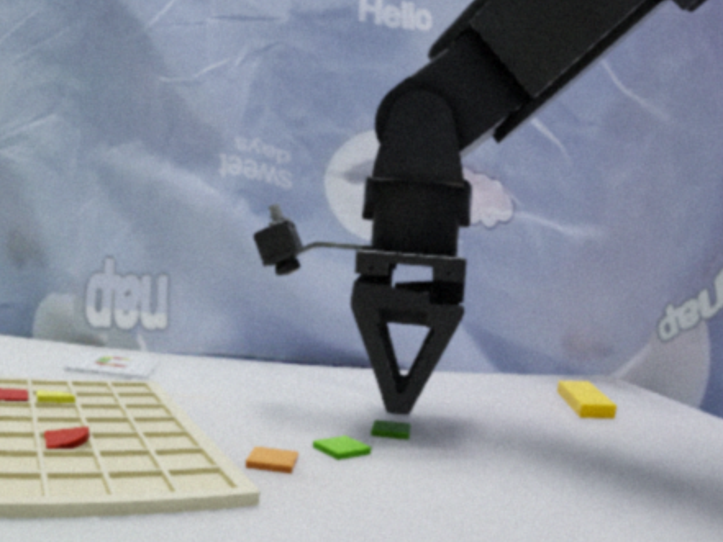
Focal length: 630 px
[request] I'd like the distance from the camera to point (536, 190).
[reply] 62.8 centimetres
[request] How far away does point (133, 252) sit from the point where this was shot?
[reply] 58.3 centimetres
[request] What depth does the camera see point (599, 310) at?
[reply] 65.5 centimetres
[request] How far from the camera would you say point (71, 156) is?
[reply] 55.7 centimetres
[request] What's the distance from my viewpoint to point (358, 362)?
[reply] 63.2 centimetres
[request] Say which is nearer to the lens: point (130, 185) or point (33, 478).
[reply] point (33, 478)
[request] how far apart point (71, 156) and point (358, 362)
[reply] 35.2 centimetres
